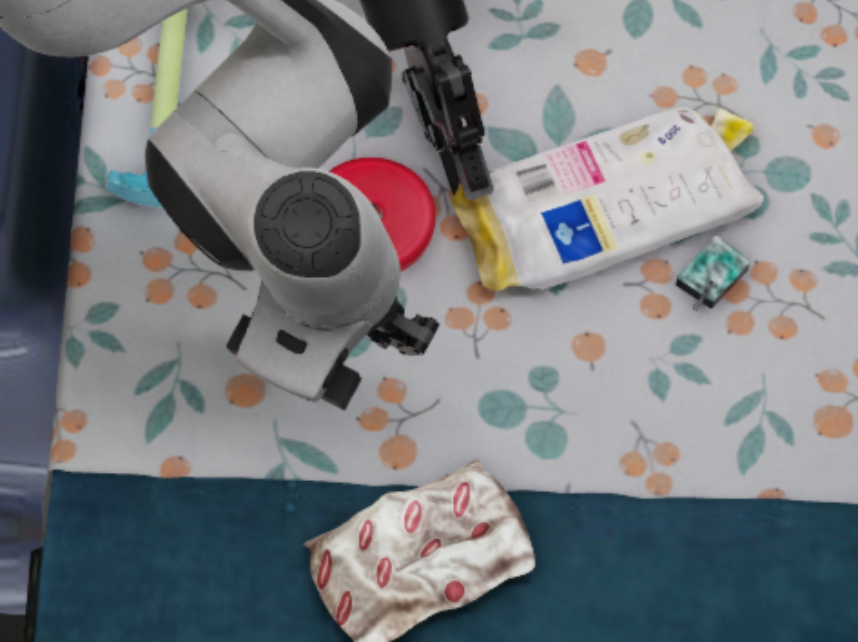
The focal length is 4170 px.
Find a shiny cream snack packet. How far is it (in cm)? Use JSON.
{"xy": [421, 535], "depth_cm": 302.4}
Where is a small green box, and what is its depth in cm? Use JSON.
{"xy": [731, 263], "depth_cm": 315.1}
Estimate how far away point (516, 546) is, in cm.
302.7
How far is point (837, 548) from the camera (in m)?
3.07
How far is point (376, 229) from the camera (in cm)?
272.2
